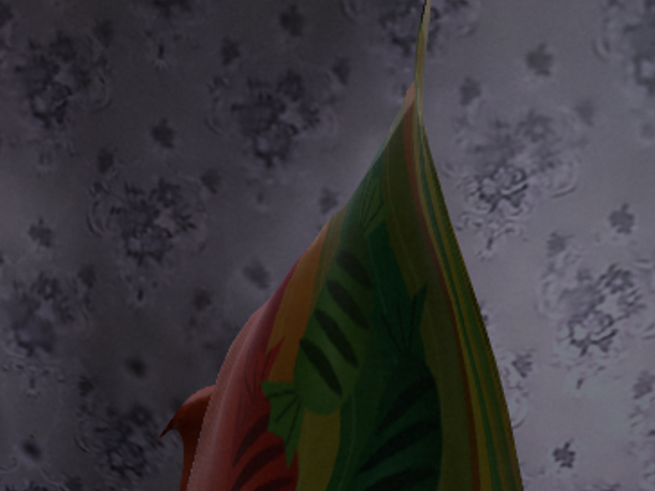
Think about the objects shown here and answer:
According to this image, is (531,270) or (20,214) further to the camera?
(20,214)

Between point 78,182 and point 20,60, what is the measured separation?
0.07 metres

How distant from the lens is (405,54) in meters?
0.44

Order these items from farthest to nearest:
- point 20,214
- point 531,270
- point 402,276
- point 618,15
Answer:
1. point 20,214
2. point 531,270
3. point 618,15
4. point 402,276

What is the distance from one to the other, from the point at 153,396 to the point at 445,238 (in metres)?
0.46

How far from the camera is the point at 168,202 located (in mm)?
482

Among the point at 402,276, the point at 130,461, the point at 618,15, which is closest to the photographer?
the point at 402,276

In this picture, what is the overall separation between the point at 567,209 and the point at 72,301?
0.26 metres

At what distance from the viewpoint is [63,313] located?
0.51 meters

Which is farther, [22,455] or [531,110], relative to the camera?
[22,455]

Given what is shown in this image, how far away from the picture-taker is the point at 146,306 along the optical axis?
502mm

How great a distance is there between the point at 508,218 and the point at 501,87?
0.06 meters

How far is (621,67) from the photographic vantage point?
424 millimetres

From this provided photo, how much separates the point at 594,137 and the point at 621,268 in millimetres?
66

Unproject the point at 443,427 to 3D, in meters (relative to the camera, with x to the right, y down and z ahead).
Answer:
(0.010, 0.015, 0.080)

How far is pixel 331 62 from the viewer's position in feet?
1.46

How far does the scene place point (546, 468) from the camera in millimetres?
490

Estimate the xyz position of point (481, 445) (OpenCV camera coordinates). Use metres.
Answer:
(0.012, 0.015, 0.072)

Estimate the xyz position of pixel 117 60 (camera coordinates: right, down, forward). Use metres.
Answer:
(-0.103, -0.091, 0.464)

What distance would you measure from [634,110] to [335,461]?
1.228 ft

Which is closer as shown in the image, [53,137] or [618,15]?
[618,15]

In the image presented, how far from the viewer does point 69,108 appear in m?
0.48

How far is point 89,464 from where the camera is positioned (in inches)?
21.21
